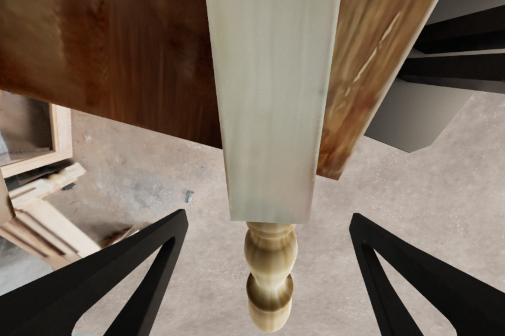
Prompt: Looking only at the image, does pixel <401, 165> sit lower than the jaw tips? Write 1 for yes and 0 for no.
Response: 0

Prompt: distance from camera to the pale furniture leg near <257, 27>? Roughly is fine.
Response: 0.09 m

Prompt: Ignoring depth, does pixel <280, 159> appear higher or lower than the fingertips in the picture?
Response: higher

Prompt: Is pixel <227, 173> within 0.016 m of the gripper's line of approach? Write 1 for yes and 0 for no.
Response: 0

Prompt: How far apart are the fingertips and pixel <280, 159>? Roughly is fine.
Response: 0.04 m

